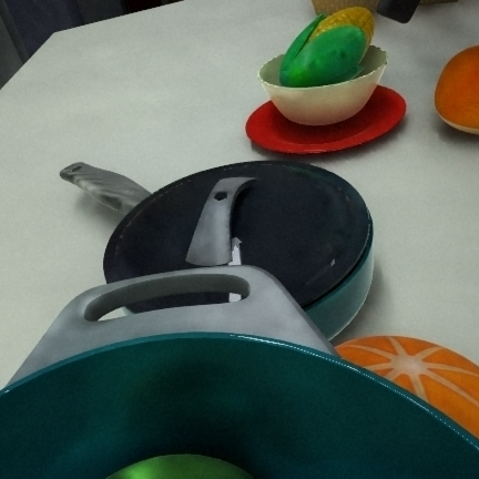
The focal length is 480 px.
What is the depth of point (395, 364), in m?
0.120
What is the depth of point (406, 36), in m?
0.420
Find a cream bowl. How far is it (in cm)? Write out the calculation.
Pixel: (356, 94)
Edge pixels: (267, 93), (378, 81)
Size in pixels = sqrt((378 - 267)^2 + (93 - 81)^2) = 112 px
True size ≈ 6.7 cm
Depth = focal length * true size / size in pixels = 480 * 6.7 / 112 = 28.7 cm
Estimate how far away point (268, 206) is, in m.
0.195
